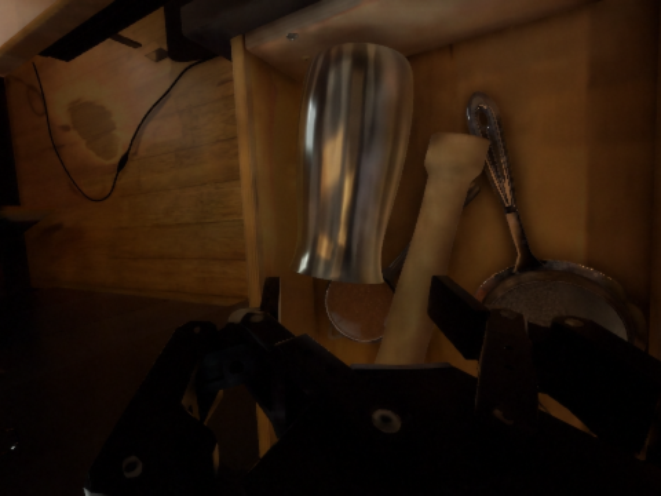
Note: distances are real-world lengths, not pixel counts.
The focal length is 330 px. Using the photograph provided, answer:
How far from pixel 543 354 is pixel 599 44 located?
0.223 m

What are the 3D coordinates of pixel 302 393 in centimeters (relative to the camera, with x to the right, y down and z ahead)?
(-0.9, 4.2, 9.7)

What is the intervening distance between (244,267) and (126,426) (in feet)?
3.594

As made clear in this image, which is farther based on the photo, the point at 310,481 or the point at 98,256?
the point at 98,256

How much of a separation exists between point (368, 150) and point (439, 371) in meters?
0.157

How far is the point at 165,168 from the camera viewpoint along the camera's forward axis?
123.7 centimetres

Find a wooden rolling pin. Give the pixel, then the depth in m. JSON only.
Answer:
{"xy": [444, 189], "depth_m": 0.244}

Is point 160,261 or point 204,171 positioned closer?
point 204,171

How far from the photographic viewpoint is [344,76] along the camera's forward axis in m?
0.217

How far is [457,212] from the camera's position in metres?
0.249

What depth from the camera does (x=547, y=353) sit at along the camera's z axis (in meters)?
0.120

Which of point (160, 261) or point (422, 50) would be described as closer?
point (422, 50)

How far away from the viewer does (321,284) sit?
1.095 ft

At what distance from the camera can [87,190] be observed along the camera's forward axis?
4.817 feet

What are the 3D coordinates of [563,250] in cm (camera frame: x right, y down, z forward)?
(15.9, 0.2, 25.3)

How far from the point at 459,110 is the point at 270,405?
0.254m

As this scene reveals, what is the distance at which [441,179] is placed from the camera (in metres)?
0.244

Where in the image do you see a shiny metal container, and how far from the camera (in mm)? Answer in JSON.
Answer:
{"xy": [371, 99], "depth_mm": 217}

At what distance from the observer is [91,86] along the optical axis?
1373 mm
